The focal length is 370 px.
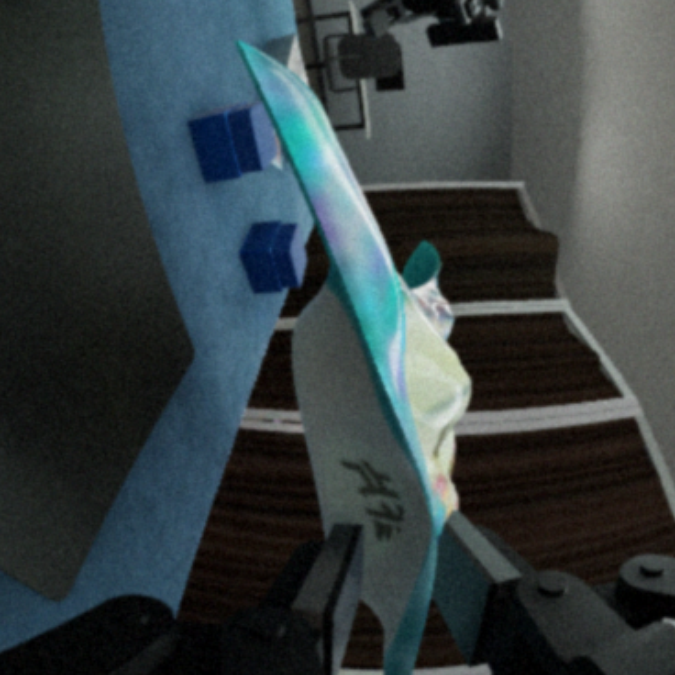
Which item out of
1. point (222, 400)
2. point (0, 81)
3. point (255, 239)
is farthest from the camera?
point (255, 239)

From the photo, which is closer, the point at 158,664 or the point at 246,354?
the point at 158,664

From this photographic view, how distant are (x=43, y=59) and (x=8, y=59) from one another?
0.024m

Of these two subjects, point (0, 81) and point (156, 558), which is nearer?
point (0, 81)

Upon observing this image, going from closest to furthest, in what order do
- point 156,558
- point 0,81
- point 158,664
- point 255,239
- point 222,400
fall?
point 158,664
point 0,81
point 156,558
point 222,400
point 255,239

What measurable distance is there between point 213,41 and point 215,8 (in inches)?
1.95

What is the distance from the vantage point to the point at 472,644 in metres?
0.050

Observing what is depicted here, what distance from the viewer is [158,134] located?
227 millimetres

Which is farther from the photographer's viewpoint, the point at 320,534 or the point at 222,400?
the point at 320,534

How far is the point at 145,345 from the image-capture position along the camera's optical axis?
0.227m

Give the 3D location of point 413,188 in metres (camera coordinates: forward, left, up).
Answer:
(1.319, -0.297, 0.566)

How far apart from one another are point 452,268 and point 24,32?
1.110 m

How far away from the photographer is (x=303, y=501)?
0.633 meters

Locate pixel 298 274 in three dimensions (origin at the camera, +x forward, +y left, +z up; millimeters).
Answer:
(416, 45, 72)

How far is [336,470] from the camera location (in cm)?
9.5

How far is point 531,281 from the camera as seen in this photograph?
1041 millimetres

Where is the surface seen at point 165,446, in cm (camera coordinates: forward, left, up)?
(25.1, 12.7, -8.4)

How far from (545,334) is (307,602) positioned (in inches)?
41.74

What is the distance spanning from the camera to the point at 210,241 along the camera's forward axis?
1.061 ft

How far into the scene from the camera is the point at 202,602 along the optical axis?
516 mm

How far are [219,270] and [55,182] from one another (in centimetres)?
20.8

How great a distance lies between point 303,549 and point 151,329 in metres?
0.207

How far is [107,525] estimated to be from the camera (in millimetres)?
178
